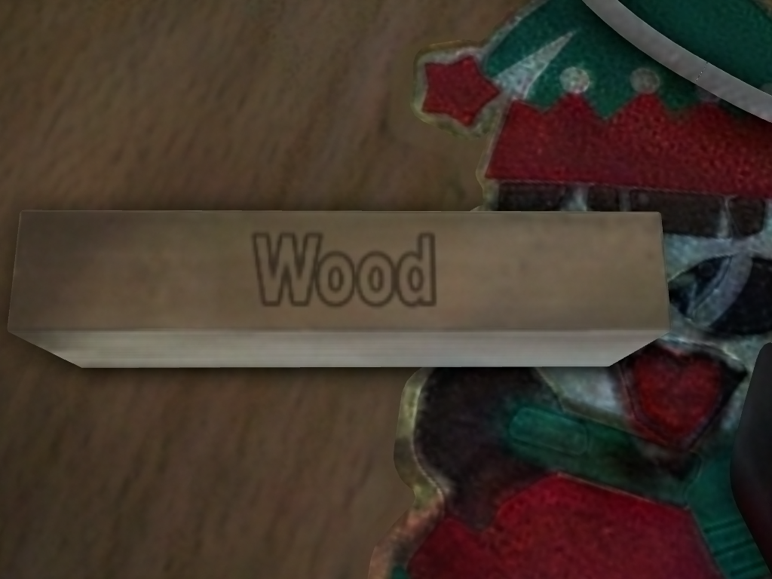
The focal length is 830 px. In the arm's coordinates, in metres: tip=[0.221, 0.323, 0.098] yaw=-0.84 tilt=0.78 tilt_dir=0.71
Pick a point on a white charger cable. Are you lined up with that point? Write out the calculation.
White charger cable: pixel (706, 70)
Spot straight below the gripper: (368, 367)
Offset right in the picture ≈ 0.050 m
Offset up in the picture ≈ 0.042 m
Picture right, in the arm's axes = (cos(yaw), sin(yaw)) = (cos(-0.84), sin(-0.84)) = (0.667, -0.745)
Picture up, in the arm's axes = (-sin(yaw), cos(yaw)) = (0.745, 0.667)
Move = offset right × picture right + offset up × picture up = 0.050 × (0.667, -0.745) + 0.042 × (0.745, 0.667) = (0.065, -0.009) m
Target = tip + move = (0.221, 0.323) + (0.065, -0.009) = (0.286, 0.314) m
Length of the move = √(0.065² + (-0.009)²) = 0.066 m
Lined up (within 0.02 m)? 0.066 ≥ 0.02, so no
